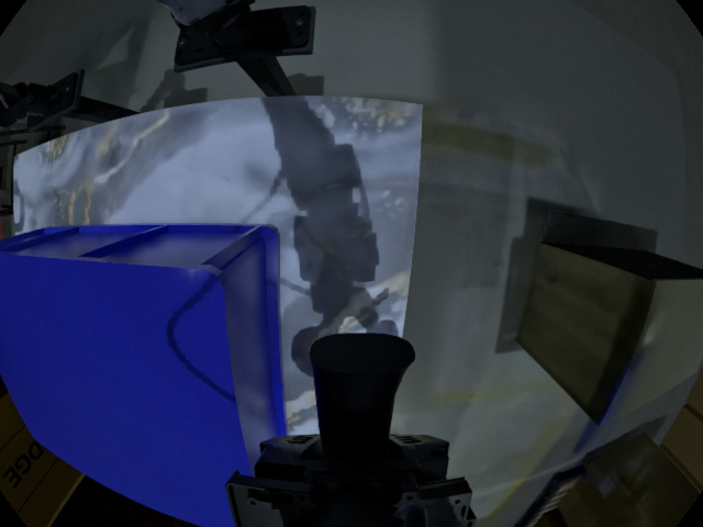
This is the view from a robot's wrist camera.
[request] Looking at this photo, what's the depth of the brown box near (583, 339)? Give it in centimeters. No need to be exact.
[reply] Its depth is about 80 cm.
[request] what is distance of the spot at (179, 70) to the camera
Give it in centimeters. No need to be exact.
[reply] Estimated at 30 cm.
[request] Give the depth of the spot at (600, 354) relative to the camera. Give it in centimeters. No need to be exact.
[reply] Depth: 70 cm.
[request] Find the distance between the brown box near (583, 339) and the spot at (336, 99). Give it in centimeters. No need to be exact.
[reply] 111 cm or so.
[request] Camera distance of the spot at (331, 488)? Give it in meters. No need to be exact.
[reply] About 0.09 m from the camera.
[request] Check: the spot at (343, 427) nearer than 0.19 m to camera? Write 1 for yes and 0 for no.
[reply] 1
